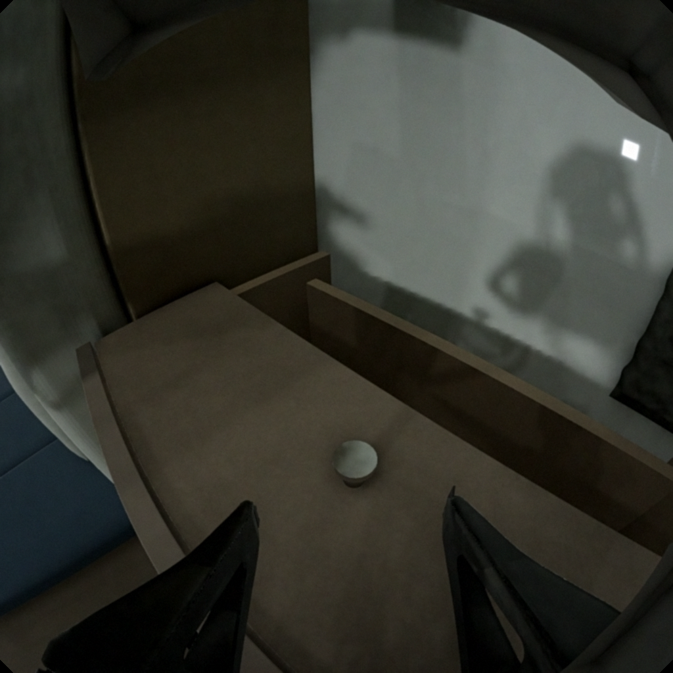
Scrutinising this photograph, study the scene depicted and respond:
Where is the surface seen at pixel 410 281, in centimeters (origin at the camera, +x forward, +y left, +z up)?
(36.8, -8.7, 6.4)

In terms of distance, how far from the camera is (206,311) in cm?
29.8

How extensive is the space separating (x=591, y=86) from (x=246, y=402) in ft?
1.157

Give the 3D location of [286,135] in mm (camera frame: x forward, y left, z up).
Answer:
(330, 60, 240)

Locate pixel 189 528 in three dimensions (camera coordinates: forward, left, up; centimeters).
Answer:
(13.5, 7.7, -10.1)

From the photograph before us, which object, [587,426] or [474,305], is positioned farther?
[474,305]

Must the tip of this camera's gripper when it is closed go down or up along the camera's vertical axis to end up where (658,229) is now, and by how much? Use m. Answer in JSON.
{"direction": "up", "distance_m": 0.139}

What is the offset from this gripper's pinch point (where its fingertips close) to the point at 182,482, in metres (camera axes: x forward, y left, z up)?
(0.066, 0.093, -0.028)

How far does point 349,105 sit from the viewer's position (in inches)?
11.75

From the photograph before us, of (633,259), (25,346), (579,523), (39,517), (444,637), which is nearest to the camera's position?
(444,637)

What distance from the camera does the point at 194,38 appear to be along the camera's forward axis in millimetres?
195

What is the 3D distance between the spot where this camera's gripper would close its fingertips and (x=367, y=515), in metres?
0.065

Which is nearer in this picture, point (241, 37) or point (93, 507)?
point (241, 37)

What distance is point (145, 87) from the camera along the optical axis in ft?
0.637

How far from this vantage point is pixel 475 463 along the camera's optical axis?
165 mm

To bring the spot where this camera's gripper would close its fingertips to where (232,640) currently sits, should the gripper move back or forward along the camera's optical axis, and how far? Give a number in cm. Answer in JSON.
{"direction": "back", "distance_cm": 3.3}

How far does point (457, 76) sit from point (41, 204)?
1.261 feet

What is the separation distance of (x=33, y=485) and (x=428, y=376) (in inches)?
30.22

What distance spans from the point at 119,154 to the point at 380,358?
366 millimetres

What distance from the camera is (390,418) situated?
0.642 feet

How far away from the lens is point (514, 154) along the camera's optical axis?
0.213 meters

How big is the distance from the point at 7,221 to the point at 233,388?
256mm

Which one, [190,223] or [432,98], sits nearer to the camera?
[432,98]

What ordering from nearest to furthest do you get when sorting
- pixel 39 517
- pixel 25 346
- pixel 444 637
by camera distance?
pixel 444 637 → pixel 25 346 → pixel 39 517

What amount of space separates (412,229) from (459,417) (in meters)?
0.217

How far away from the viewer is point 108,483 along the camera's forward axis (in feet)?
1.434

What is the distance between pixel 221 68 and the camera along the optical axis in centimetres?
23.3
